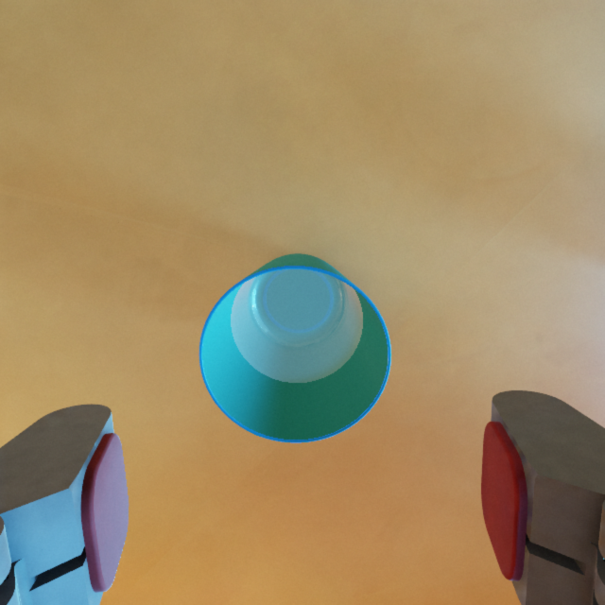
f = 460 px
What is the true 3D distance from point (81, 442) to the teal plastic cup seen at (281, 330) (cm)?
approximately 13.0 centimeters

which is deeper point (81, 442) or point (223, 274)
point (223, 274)

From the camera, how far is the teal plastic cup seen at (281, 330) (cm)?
approximately 23.3 centimeters

